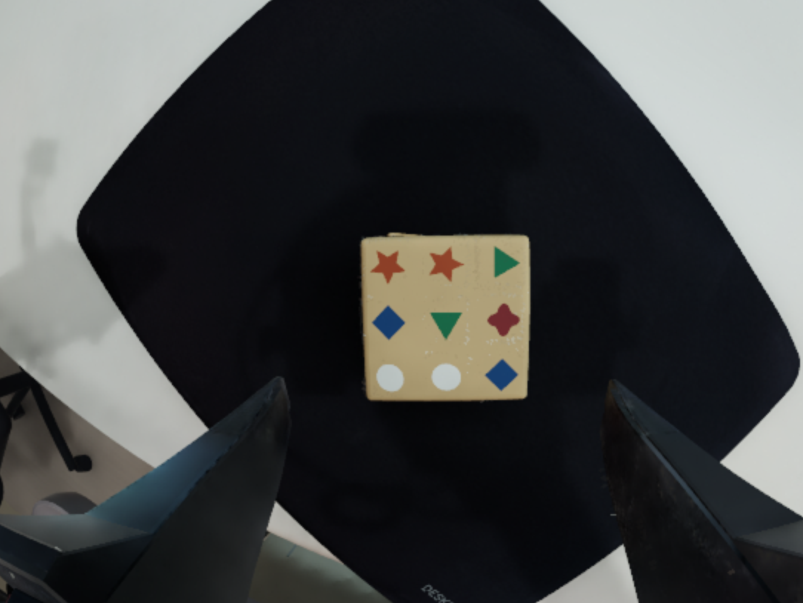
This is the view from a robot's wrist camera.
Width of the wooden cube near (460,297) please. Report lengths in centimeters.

Roughly 5.7 centimeters.

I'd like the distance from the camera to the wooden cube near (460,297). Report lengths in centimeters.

Maybe 15.0 centimeters.

